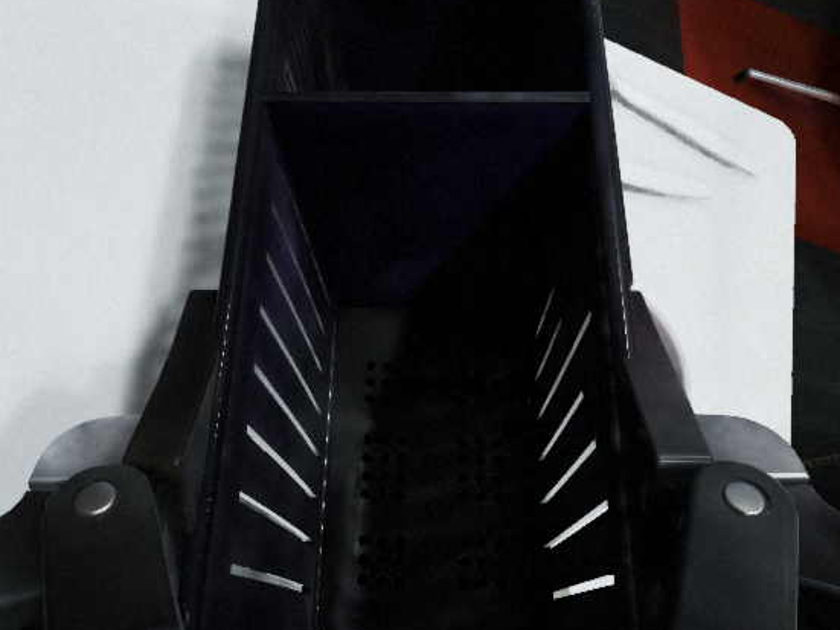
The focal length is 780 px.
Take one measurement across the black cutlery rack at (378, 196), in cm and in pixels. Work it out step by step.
True size ≈ 6.2 cm
Opposite edges: (226, 236), (628, 236)
Size in the image = 628 - 226 = 402 px
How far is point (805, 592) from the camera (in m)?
0.084
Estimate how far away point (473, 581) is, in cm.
18.5
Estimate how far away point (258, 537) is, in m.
0.128
